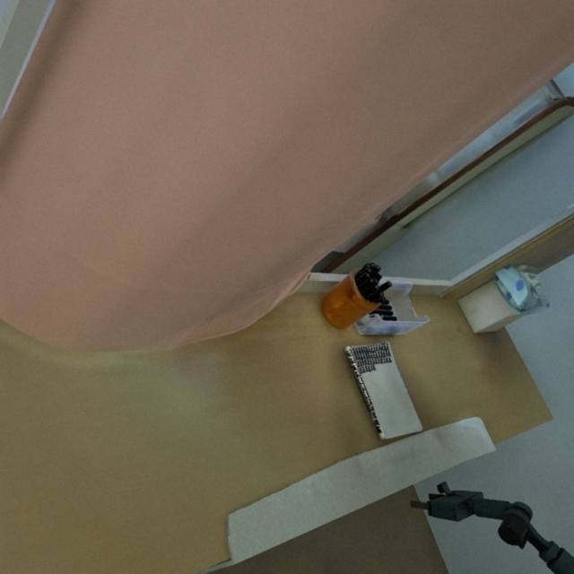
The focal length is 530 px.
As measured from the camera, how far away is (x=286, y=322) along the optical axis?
3.561 ft

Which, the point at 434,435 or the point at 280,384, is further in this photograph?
the point at 434,435

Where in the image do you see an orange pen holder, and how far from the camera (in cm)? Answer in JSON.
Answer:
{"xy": [337, 312], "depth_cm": 114.5}

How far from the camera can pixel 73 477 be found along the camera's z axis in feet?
2.202

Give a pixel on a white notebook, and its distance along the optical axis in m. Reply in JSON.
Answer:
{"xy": [389, 395], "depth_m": 1.159}

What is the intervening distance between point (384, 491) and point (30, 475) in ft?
2.098

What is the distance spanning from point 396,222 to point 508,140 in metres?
0.526

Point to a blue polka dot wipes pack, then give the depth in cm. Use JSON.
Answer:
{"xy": [520, 286], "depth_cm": 147.6}

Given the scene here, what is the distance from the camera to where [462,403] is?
136.8cm

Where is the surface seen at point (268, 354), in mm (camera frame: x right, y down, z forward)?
(-35, 129, 1005)

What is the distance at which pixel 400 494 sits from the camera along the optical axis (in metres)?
2.179

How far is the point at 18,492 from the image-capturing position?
2.047 ft

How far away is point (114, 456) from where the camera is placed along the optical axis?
0.718 meters

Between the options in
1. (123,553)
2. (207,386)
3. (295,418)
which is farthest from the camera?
(295,418)

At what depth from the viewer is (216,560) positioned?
2.419 ft

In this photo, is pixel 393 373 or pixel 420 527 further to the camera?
pixel 420 527

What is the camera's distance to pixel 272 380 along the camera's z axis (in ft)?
3.206

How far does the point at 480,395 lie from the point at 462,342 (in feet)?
0.537

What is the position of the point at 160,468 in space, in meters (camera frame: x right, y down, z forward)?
(-0.179, 0.258, 0.752)

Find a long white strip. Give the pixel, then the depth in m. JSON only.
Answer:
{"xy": [437, 448], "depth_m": 1.188}

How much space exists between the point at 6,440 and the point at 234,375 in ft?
1.239
